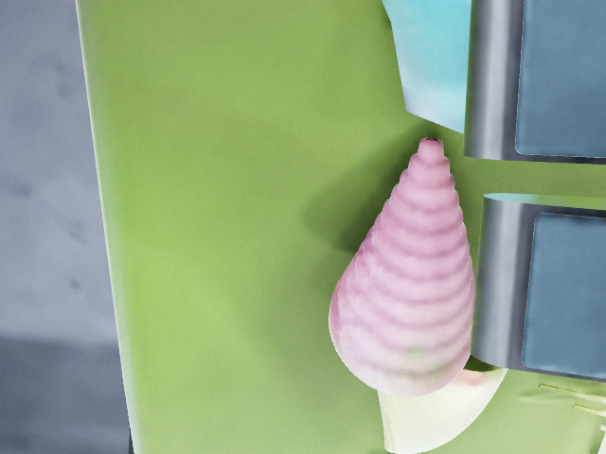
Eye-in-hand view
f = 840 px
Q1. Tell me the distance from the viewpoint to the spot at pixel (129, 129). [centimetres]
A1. 21.9 centimetres

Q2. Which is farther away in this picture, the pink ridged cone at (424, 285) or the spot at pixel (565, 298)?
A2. the pink ridged cone at (424, 285)

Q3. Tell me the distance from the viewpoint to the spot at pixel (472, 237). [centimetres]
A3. 24.7 centimetres

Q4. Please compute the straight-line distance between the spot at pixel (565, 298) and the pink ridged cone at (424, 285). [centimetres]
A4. 10.4 centimetres

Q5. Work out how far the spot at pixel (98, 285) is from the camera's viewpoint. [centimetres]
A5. 147.8 centimetres

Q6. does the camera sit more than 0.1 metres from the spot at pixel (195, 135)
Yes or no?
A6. yes

